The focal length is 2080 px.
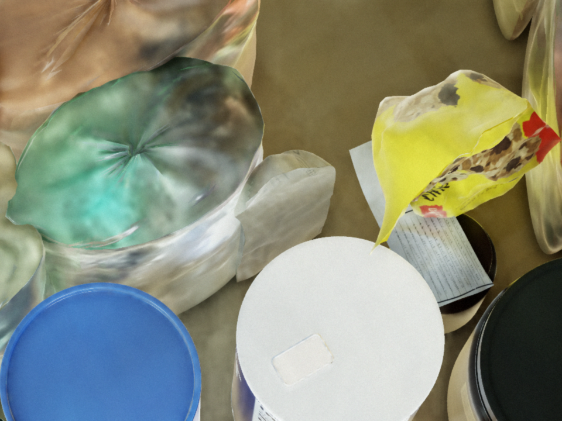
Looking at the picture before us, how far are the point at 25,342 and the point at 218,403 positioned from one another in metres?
0.208

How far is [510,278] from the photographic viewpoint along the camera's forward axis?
3.216 ft

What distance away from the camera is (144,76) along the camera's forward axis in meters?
0.824

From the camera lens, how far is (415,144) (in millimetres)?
796

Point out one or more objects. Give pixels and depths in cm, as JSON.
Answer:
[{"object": "yellow bag", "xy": [422, 135], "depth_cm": 79.5}, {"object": "green bag", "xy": [127, 203], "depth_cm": 81.5}]

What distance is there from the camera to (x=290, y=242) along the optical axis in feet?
3.140

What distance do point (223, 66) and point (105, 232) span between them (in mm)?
82

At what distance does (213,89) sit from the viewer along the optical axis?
826mm

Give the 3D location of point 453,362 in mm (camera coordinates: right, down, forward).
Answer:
(80, 71, 968)

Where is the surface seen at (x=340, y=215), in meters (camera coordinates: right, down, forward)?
(0.028, 0.002, 0.985)

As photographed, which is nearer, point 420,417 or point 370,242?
point 370,242

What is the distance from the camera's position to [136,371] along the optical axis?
0.764 m

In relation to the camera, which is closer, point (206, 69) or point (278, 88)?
point (206, 69)

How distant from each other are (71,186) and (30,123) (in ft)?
0.127

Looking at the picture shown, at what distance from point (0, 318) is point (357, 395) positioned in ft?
0.478

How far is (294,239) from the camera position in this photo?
0.956m

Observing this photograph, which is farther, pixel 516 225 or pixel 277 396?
pixel 516 225

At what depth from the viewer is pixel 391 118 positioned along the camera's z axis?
83.5 cm
